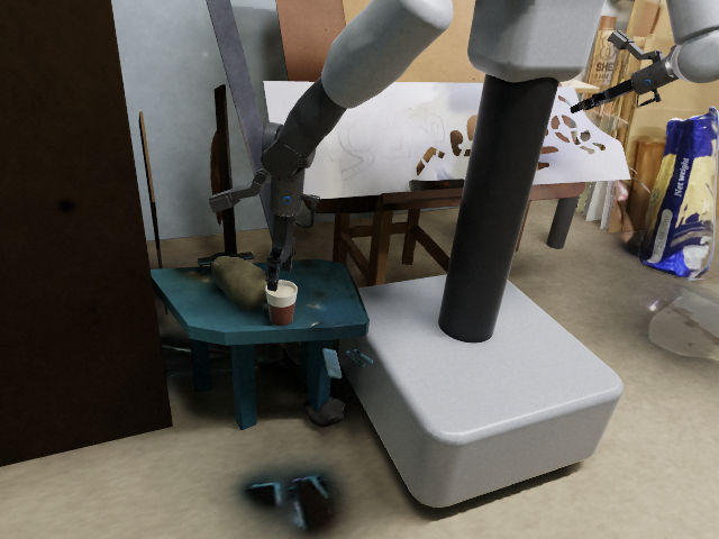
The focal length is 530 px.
**Question:** Report the depth value at the long grey strip at (x=217, y=8).
[1] 1.082 meters
[2] 0.677 meters
**Answer:** [1]

**Question:** I'd like to know the distance between the long grey strip at (x=217, y=8) and the tan lumpy block at (x=244, y=286).
[1] 0.188 meters
[2] 0.578 meters
[3] 1.013 meters
[4] 0.330 meters
**Answer:** [2]

**Question:** Depth check: is the point at (x=553, y=421) in front of the point at (x=494, y=30) from the camera's point of view?
[1] Yes
[2] No
**Answer:** [2]

**Question:** In this picture, how far from the camera is the tan lumpy block at (x=244, y=286)?
[1] 1.037 meters
[2] 1.557 meters
[3] 2.339 meters
[4] 3.512 meters
**Answer:** [1]

